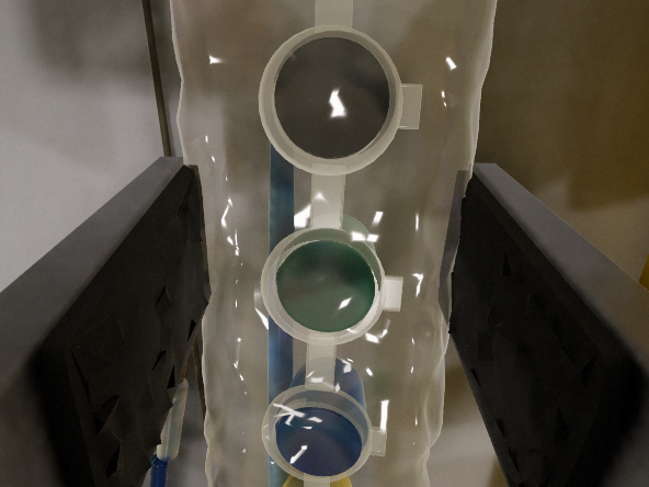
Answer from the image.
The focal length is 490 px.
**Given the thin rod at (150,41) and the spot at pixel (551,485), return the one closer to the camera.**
It's the spot at pixel (551,485).

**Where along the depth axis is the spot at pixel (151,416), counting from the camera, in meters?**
Somewhere near 0.053 meters.

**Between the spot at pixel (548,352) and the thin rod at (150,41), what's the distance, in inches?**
That's roughly 3.5 inches.

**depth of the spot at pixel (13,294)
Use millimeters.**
Looks like 40 millimeters.

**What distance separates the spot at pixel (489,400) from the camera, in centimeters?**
Roughly 5.8 centimeters.

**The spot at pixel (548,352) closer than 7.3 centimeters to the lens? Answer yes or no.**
yes

